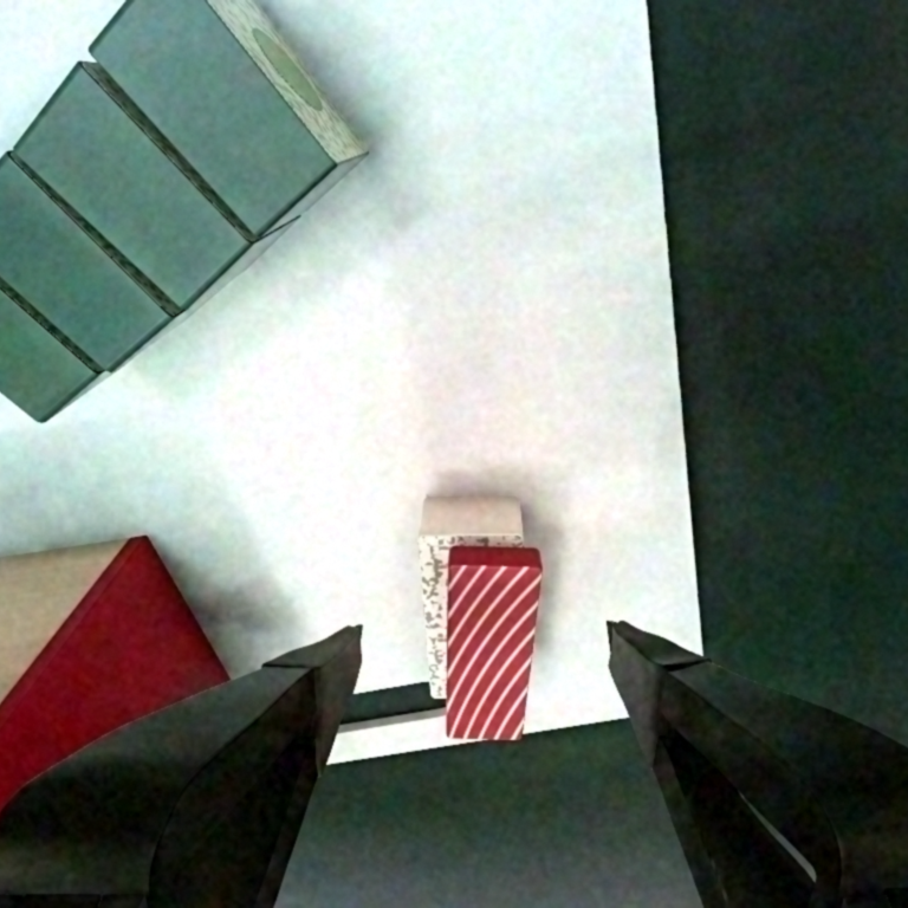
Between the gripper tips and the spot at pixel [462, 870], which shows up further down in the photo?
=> the spot at pixel [462, 870]
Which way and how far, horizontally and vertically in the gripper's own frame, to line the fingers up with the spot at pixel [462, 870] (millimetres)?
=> 11 millimetres to the left, 231 millimetres down
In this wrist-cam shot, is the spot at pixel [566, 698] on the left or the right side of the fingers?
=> right
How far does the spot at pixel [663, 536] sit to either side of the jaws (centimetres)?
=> 6 centimetres to the right
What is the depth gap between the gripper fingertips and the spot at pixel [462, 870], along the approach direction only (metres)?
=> 0.10 metres
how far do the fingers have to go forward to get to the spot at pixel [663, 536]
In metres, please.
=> 0.05 metres
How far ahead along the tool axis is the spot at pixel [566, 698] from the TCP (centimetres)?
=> 6 centimetres
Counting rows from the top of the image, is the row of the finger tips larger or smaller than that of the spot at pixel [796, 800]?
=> smaller
